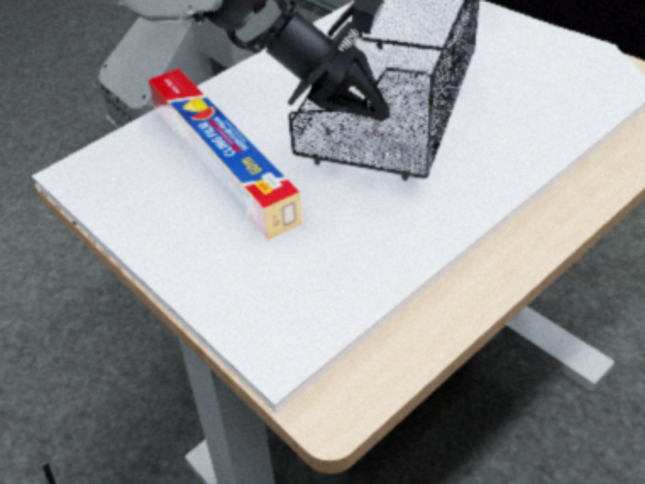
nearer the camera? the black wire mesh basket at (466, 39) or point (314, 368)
Between the black wire mesh basket at (466, 39) and point (314, 368), the one closer to the camera is point (314, 368).
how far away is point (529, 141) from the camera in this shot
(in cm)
In camera coordinates, point (529, 141) has a depth of 102.0 centimetres.
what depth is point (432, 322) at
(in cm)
The camera sees point (432, 322) at a depth of 84.2 centimetres.
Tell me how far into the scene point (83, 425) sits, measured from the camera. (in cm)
Point (83, 425) sits 148.1 centimetres from the camera.
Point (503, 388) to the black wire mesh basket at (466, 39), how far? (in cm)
A straight line from point (503, 388) to the black wire mesh basket at (466, 39) would be 78.8 centimetres long.
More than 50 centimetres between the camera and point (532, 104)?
yes
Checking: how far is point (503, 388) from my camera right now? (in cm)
As far as I can tell, point (503, 388) is 152.4 centimetres from the camera.
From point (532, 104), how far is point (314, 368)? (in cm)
Taking depth into account, point (532, 104) and point (314, 368) are 52.9 centimetres apart.
